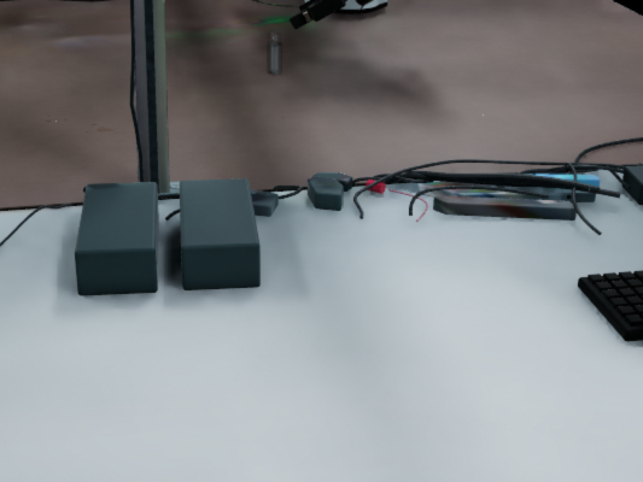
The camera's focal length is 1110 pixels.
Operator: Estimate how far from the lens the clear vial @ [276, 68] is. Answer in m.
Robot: 2.00
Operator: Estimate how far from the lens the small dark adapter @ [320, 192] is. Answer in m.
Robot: 1.46
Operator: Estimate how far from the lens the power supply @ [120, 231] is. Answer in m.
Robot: 1.26
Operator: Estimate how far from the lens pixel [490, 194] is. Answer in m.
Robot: 1.49
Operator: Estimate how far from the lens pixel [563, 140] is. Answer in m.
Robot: 1.72
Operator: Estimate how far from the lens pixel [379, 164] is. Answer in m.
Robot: 1.62
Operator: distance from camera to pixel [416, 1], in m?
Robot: 2.56
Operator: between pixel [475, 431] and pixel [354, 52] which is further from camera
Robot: pixel [354, 52]
